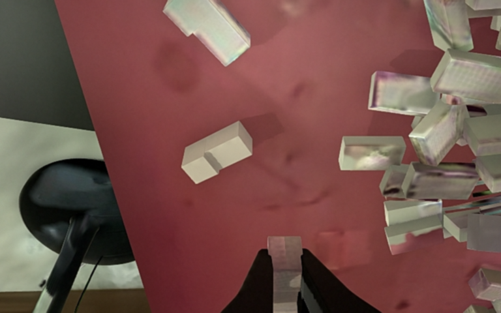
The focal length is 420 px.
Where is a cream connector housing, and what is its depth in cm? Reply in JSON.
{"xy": [213, 152], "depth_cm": 14.7}
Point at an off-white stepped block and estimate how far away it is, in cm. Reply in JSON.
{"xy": [188, 12], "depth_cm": 11.7}
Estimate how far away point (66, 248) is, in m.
1.01
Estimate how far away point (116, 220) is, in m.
1.11
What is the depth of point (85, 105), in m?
0.68
